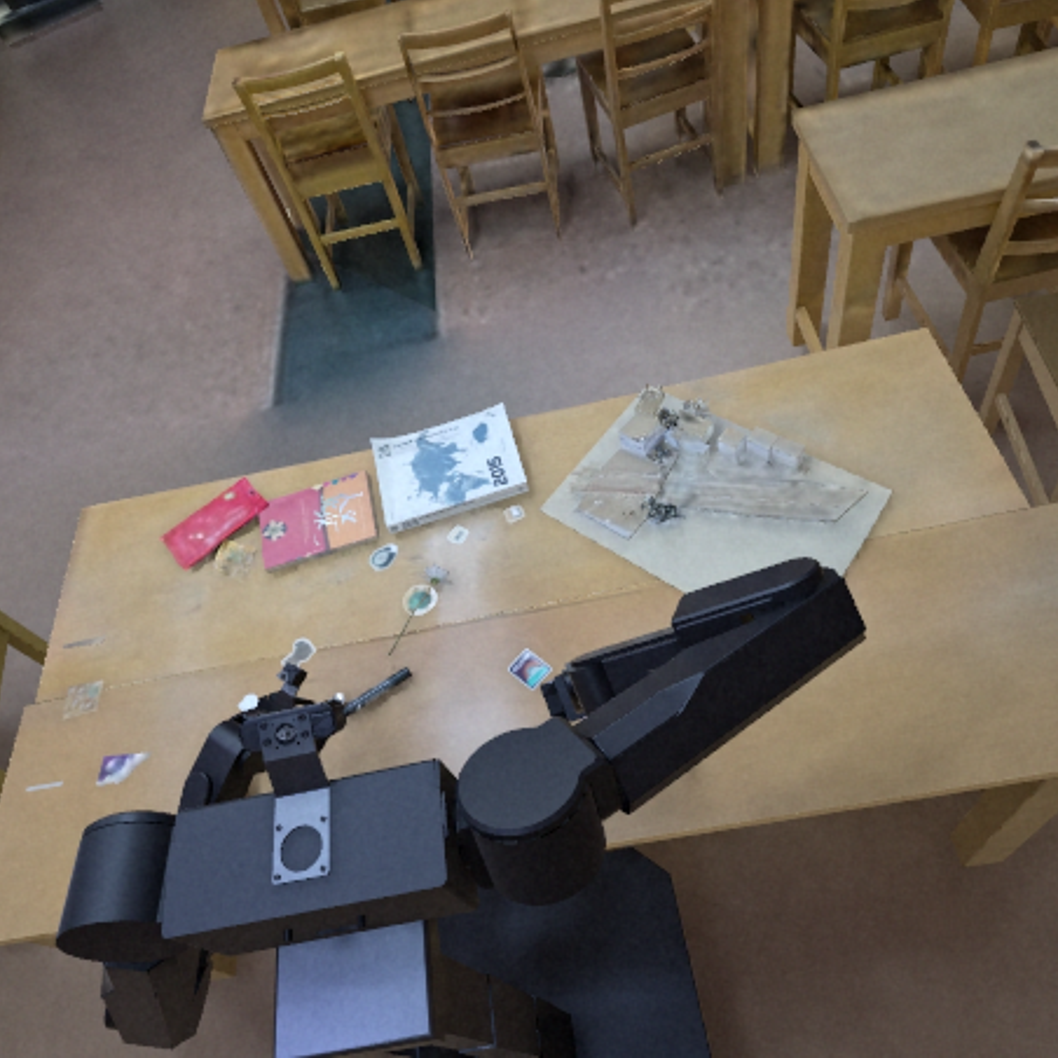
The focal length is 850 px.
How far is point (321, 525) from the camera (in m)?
1.66
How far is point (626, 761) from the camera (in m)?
0.79
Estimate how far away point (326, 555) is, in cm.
163.7
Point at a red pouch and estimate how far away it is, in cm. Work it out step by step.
Position in the image: (188, 544)
Opposite edges: (173, 554), (257, 491)
Span in the image = √((257 - 173)² + (554 - 491)²) = 105 px
Physical span ≈ 20.4 cm
Distance from the camera = focal length · physical span / span in the image = 850 · 20.4 / 105 = 165.1 cm
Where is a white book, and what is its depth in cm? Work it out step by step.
Position in the image: (490, 464)
Opposite edges: (379, 486), (517, 449)
Span in the image = √((517 - 379)² + (486 - 449)²) = 143 px
Physical span ≈ 27.8 cm
Distance from the camera = focal length · physical span / span in the image = 850 · 27.8 / 143 = 165.2 cm
